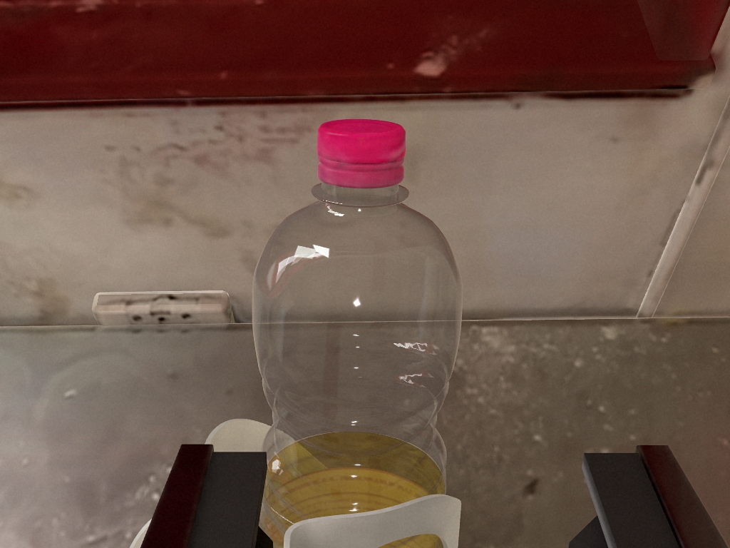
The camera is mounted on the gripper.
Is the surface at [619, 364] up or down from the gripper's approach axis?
down
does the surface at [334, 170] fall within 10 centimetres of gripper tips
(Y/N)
N
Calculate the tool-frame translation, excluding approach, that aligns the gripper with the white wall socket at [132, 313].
left by 14.7 centimetres and down by 16.9 centimetres
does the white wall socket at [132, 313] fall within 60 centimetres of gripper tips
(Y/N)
Y
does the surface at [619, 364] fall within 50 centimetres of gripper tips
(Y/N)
Y
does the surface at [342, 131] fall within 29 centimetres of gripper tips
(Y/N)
Y
